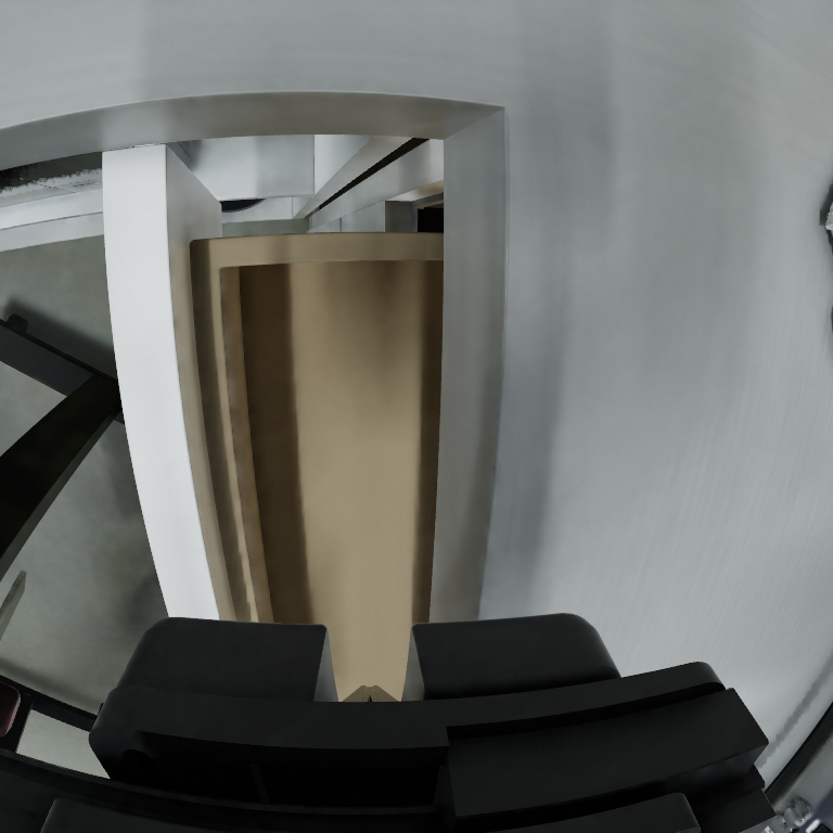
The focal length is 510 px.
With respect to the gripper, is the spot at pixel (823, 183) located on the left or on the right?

right

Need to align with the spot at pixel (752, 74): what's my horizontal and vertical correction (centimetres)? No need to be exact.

11 to the right, then 19 up

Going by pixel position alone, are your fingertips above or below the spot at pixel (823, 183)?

below

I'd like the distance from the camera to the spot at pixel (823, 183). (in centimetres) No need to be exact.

11

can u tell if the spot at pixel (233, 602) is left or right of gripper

left

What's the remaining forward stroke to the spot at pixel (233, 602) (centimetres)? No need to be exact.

6

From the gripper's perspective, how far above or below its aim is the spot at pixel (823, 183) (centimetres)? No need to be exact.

17 up

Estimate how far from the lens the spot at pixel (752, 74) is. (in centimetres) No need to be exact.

10

